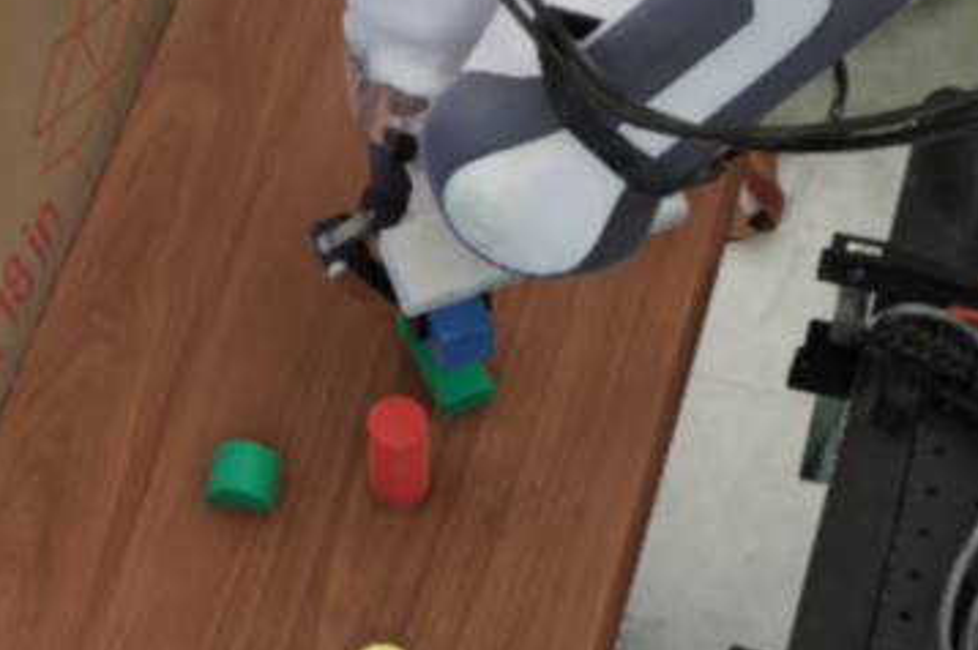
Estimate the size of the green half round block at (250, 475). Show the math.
Physical size: about 3.6 cm
Edges: (210, 468), (278, 481)
Size in the image = sqrt((278 - 210)^2 + (481 - 468)^2) = 69 px
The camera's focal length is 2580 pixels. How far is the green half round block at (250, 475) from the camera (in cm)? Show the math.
Depth = focal length * physical size / size in the image = 2580 * 3.6 / 69 = 134.6 cm
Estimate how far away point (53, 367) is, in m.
1.40
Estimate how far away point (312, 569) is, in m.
1.32
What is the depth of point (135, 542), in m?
1.34
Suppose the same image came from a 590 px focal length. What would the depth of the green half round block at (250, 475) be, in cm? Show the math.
Depth = focal length * physical size / size in the image = 590 * 3.6 / 69 = 30.8 cm
